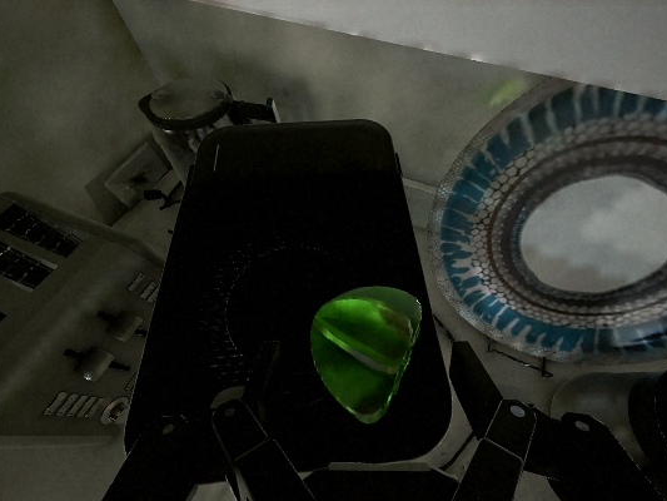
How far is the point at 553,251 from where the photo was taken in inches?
15.50

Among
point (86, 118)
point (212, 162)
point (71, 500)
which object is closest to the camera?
point (212, 162)

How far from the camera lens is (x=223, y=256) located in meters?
0.201

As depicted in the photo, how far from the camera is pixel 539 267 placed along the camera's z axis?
41.1 cm

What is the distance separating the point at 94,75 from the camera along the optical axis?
0.538 meters

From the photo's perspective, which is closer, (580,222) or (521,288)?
(580,222)

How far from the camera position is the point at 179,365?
0.548 ft

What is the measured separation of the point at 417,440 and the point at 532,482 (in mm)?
408

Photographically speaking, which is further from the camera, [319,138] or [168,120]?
[168,120]

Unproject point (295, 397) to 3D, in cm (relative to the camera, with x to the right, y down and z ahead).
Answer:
(-1.9, 7.7, 15.7)

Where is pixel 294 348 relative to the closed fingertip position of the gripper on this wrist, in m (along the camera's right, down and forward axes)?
(-0.039, 0.006, 0.008)

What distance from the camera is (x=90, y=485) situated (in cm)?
43.2

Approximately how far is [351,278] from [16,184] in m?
0.606

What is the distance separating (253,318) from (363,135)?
0.178m

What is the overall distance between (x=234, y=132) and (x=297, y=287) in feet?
0.537

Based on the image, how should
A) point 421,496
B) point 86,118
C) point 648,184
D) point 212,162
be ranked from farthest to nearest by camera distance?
1. point 86,118
2. point 648,184
3. point 212,162
4. point 421,496

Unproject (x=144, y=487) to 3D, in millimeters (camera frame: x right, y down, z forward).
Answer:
(-50, 64, 83)

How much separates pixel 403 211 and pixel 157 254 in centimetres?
36.7

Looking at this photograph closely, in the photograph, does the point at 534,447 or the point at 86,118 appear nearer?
the point at 534,447

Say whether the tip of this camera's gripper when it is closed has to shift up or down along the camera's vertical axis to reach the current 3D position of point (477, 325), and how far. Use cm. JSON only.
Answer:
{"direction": "down", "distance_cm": 7.7}

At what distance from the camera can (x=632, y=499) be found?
0.072 meters

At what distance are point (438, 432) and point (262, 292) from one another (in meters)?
0.125

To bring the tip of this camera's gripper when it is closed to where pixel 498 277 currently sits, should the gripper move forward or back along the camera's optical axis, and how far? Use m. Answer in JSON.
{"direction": "forward", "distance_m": 0.283}

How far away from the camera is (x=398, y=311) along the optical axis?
0.119 meters

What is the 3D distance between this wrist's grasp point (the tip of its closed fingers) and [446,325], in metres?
0.402

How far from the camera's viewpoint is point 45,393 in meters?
0.345

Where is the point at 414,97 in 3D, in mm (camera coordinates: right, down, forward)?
(119, -222, 419)
